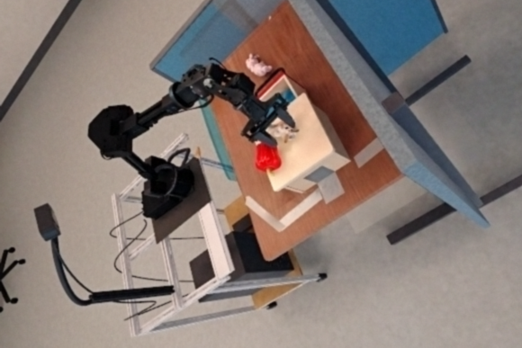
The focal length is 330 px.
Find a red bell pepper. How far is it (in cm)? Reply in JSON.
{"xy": [270, 159], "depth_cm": 63.2}
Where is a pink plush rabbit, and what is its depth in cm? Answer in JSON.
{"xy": [260, 68], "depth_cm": 87.0}
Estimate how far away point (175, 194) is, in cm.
92.5
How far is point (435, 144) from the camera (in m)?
0.519
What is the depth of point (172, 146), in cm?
110.8
